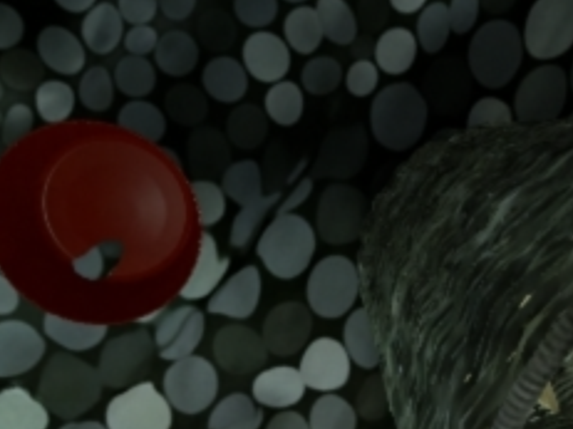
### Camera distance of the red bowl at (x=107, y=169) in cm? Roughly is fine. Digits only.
39

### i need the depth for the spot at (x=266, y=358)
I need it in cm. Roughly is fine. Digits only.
42

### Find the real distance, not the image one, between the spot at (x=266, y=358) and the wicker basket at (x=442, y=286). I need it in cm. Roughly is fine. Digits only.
22

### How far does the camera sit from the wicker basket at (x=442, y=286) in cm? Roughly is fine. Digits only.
24

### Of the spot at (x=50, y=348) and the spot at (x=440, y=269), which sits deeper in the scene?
spot at (x=50, y=348)

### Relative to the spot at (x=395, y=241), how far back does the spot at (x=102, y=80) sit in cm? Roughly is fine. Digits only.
6

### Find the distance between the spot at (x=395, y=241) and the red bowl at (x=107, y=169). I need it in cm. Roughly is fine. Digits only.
19

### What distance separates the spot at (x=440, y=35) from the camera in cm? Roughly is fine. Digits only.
40

